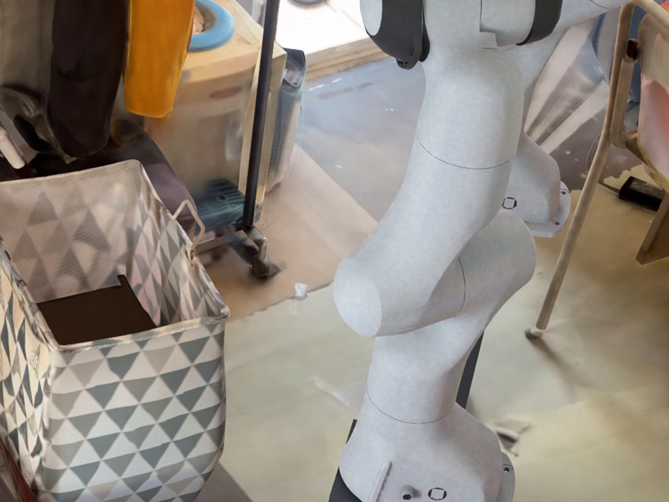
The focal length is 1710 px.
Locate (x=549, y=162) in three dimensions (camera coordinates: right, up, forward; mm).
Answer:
(325, 134, 2591)

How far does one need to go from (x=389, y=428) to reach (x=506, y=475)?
0.208 metres

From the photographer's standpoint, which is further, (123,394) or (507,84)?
(123,394)

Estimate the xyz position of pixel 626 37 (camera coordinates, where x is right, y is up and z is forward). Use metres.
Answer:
(0.467, 0.341, 2.734)

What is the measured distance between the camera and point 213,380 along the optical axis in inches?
91.50

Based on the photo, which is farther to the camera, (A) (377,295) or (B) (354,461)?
(B) (354,461)

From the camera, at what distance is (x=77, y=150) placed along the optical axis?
261.0 cm

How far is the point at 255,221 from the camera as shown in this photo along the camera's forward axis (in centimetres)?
322.0

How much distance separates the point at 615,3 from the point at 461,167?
55.7 centimetres

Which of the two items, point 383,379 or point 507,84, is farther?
point 383,379

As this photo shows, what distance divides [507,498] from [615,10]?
1.693 meters

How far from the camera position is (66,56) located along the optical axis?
99.37 inches

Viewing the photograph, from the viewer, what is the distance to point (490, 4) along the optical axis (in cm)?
176.8

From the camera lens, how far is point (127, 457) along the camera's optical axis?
2.337 meters

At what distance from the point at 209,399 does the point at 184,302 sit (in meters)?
0.162

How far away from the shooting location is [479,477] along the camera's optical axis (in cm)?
208.9

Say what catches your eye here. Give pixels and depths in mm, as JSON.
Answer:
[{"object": "clothes rack", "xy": [244, 224], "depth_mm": 3126}, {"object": "dark coat", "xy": [67, 41], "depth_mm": 2511}]

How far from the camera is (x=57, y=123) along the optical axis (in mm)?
2582
